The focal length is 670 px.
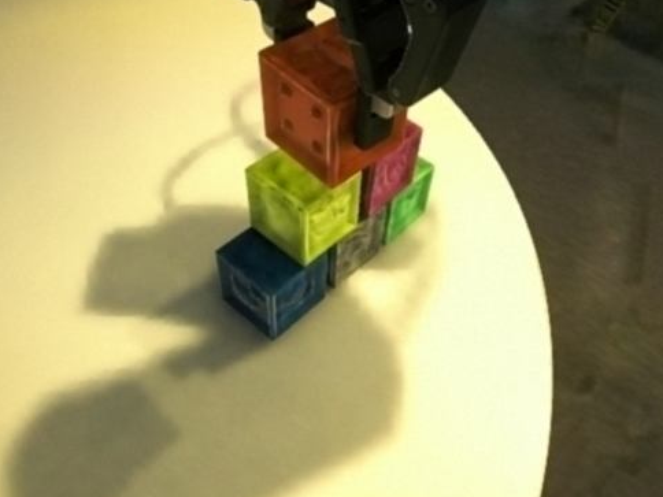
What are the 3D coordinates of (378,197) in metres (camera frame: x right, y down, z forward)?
(0.035, -0.037, 0.483)

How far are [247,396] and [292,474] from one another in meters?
0.061

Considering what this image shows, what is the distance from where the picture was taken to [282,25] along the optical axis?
12.65 inches

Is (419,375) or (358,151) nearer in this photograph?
(358,151)

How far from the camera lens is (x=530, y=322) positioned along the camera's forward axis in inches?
19.36

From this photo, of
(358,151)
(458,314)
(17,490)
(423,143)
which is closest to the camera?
(358,151)

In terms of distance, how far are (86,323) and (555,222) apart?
1338 mm

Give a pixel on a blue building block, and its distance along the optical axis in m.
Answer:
(285, 293), 0.455 m

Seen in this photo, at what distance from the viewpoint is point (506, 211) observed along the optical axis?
0.567 metres

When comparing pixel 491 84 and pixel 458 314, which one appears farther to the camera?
pixel 491 84

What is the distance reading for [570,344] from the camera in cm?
137.1

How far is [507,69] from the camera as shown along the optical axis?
79.75 inches

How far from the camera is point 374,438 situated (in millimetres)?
428

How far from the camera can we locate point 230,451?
0.421 m

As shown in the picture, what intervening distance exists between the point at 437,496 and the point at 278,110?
0.810 ft

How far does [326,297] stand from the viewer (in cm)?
50.0

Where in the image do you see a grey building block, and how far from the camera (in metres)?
(341, 252), 0.488 metres

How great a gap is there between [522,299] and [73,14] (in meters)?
0.559

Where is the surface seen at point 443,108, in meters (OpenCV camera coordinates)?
(0.112, -0.139, 0.658)
